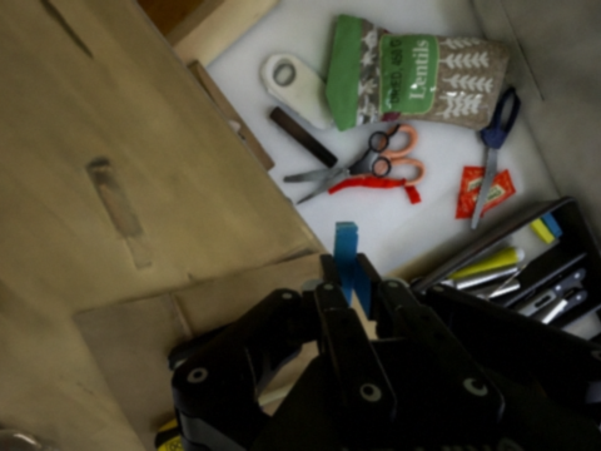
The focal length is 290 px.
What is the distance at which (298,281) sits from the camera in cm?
23.1

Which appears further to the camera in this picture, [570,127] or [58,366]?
[570,127]

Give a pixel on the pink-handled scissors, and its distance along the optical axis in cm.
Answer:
(374, 183), 39.8 cm

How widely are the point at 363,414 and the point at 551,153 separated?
0.496 meters

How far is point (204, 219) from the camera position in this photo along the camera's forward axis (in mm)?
212

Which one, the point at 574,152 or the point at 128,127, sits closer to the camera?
the point at 128,127

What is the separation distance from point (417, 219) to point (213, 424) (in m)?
0.416

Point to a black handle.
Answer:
(277, 114)

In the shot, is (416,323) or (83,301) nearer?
(416,323)

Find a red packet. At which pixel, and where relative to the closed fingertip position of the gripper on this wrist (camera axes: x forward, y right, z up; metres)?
[505, 183], offset (0.252, 0.271, 0.087)

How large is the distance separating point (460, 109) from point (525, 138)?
14.1 cm

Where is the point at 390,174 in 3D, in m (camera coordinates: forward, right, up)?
(0.411, 0.126, 0.072)

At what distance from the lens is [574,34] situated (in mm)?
287

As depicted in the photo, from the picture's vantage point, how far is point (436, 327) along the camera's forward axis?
0.091 meters

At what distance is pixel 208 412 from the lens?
74 mm

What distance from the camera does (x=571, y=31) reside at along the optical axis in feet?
0.943

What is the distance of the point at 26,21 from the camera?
0.168 m

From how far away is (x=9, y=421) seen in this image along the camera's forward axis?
246 millimetres

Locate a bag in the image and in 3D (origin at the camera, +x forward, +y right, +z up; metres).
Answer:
(362, 72), at (0.346, 0.074, 0.185)

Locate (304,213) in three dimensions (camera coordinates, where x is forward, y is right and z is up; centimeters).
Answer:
(41.5, 0.5, 1.7)

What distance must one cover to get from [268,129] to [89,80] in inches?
8.72
